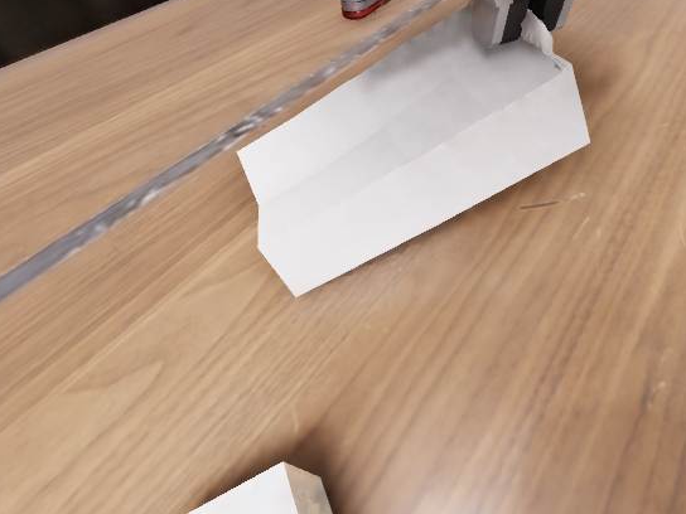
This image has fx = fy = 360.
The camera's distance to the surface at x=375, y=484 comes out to 13.3 centimeters.
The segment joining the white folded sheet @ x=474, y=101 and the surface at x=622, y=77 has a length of 18.9 centimeters.
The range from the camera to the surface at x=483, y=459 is 13.2 centimeters.
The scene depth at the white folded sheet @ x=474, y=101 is 14.7 centimeters.
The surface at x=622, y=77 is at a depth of 24.2 centimeters.
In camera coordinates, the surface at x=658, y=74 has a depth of 23.9 centimeters.
